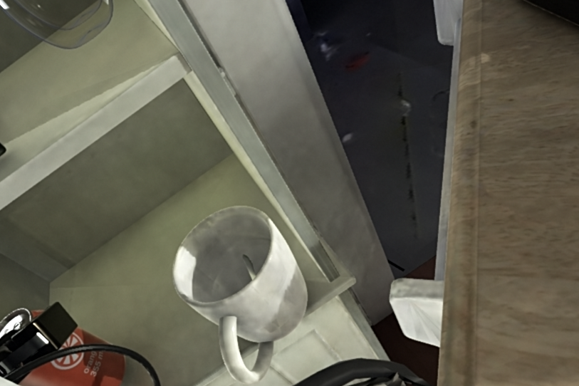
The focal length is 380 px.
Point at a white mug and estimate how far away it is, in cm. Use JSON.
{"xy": [218, 295], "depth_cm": 36.1}
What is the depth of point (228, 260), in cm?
36.8
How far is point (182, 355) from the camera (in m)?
0.40
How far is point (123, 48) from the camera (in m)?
0.25
